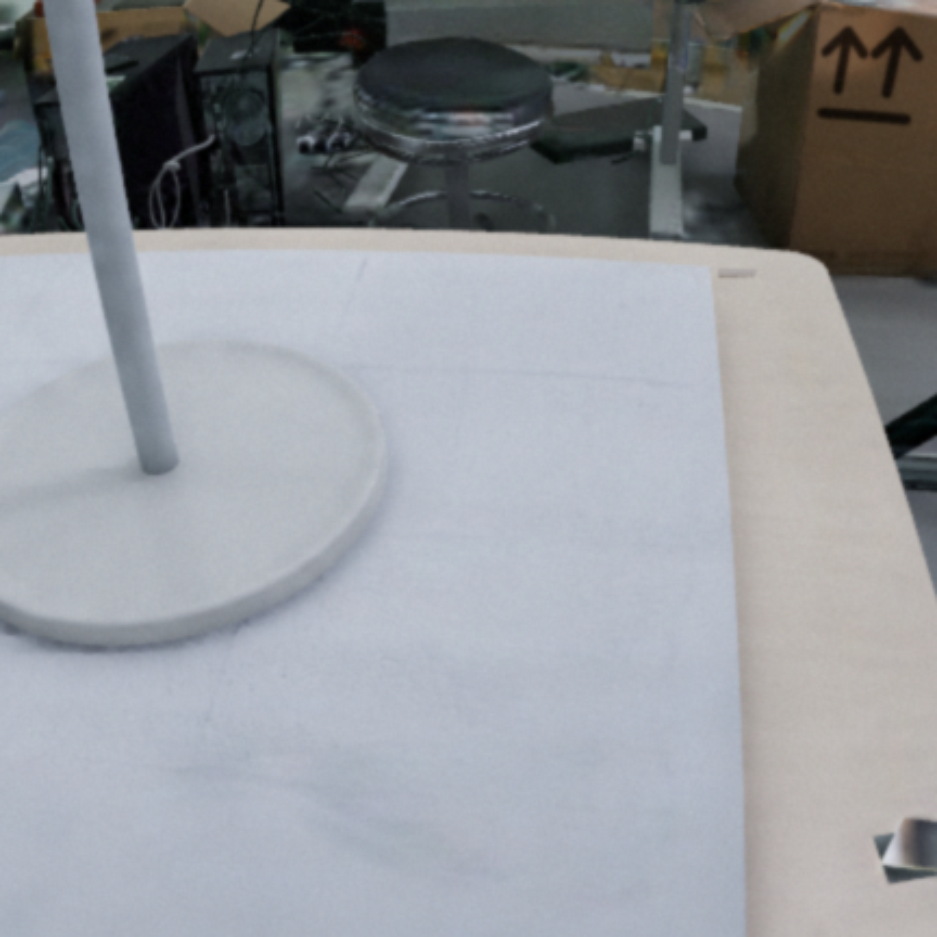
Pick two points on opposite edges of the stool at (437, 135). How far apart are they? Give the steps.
Real size ~ 25.9 cm
Edges: (362, 135), (540, 135)
Size in pixels = 540 - 362 = 178 px
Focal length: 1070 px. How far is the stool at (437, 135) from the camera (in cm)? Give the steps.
Depth = focal length * real size / size in pixels = 1070 * 25.9 / 178 = 155.7 cm
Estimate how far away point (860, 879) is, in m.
0.35
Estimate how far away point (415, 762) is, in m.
0.37
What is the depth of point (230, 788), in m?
0.36
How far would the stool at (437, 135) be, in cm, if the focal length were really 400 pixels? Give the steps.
Depth = focal length * real size / size in pixels = 400 * 25.9 / 178 = 58.2 cm
